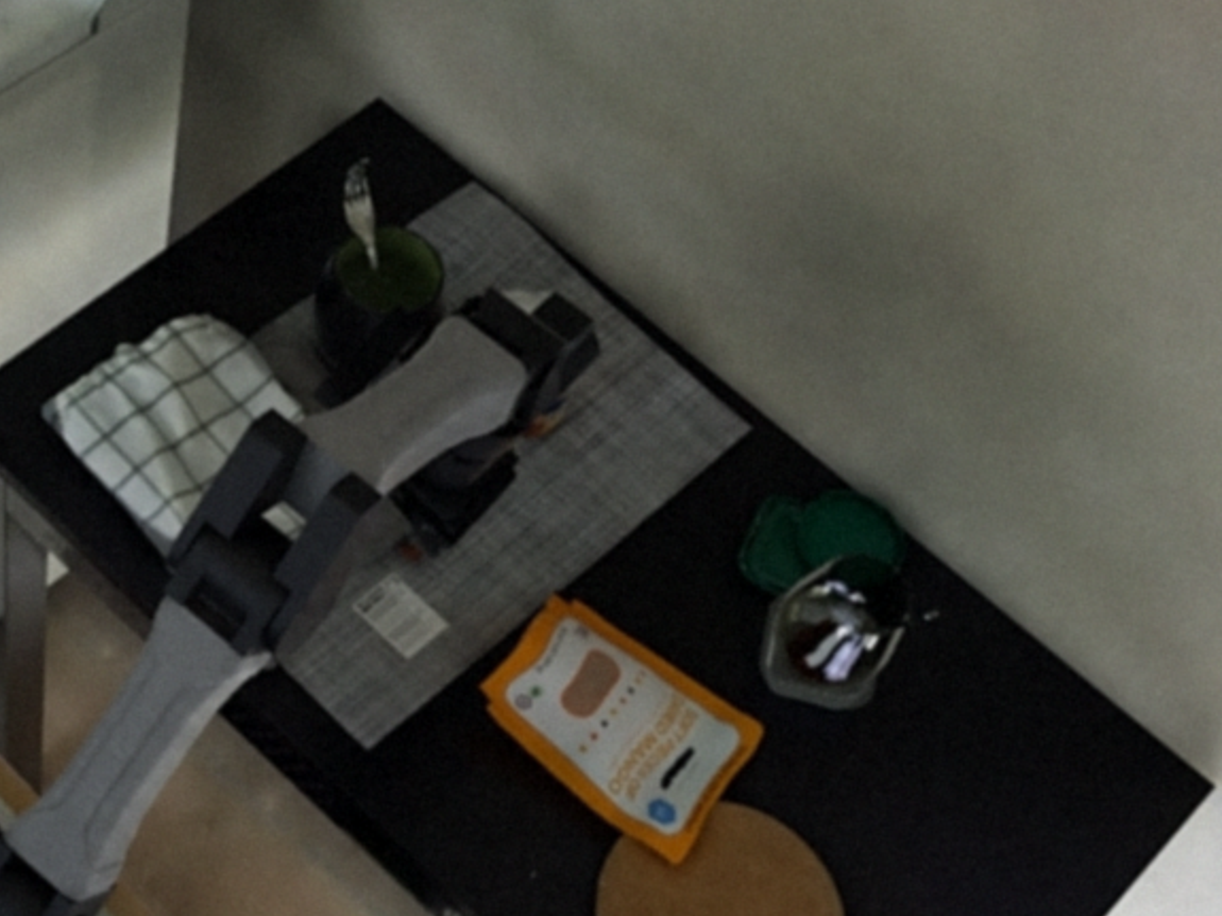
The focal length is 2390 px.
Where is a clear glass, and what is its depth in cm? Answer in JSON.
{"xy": [804, 634], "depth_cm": 174.8}
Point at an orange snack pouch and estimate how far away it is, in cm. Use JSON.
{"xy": [638, 761], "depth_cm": 175.5}
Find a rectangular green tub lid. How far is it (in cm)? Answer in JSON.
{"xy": [776, 560], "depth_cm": 188.1}
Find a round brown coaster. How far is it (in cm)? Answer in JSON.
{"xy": [764, 908], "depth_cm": 171.4}
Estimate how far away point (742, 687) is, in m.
1.82
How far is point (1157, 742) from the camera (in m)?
1.84
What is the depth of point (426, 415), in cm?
147.2
